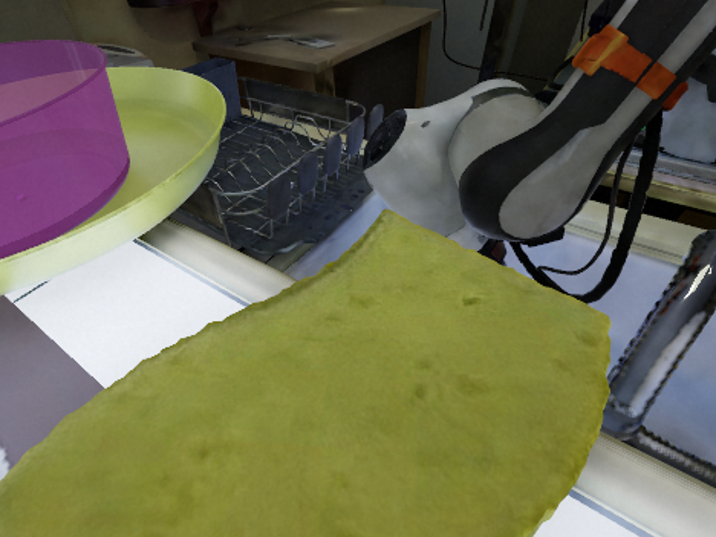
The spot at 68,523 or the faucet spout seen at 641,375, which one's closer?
the spot at 68,523
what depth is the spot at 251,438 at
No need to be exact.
7 centimetres
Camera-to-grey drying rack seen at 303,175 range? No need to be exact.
45 centimetres
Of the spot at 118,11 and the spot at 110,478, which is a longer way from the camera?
the spot at 118,11
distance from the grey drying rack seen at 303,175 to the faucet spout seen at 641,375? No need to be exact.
38 centimetres
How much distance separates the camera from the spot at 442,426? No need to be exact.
7 centimetres
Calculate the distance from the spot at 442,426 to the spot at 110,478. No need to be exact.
6 centimetres
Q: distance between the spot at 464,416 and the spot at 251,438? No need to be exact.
4 centimetres
